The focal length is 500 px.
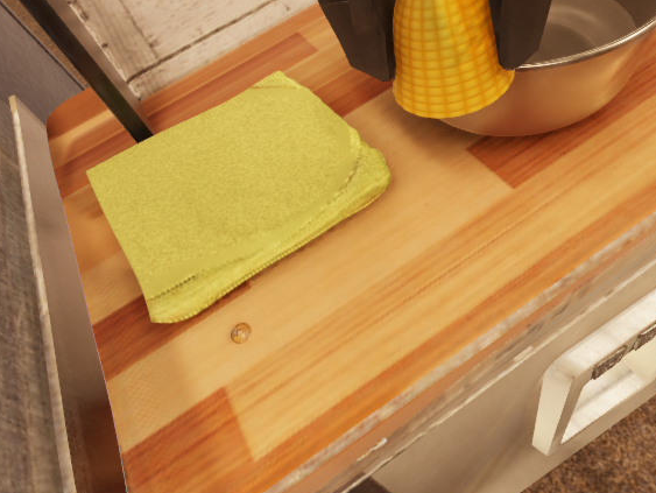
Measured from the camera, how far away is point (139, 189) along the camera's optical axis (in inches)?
9.37

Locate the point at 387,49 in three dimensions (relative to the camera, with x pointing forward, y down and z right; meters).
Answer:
(0.143, -0.059, 0.018)

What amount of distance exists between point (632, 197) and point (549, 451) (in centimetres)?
26.8

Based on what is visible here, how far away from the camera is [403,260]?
0.615 ft

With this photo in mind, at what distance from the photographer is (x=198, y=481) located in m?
0.165

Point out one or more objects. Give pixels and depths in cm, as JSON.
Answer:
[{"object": "green cloth", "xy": [260, 175], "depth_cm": 22.2}, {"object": "yellow corn", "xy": [429, 67], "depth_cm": 14.3}]

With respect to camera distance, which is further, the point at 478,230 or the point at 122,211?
the point at 122,211

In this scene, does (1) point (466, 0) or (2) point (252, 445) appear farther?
(2) point (252, 445)

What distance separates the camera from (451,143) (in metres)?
0.212

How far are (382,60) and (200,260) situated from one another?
0.353ft

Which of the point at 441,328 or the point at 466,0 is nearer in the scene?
the point at 466,0

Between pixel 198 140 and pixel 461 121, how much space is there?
128mm

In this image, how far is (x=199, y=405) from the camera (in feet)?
0.590

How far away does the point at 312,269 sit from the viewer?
0.647 feet

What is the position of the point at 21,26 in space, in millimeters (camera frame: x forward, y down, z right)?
(639, -282, -387)

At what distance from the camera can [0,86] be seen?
0.421 m

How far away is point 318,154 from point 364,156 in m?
0.022

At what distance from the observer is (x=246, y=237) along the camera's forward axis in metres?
0.202
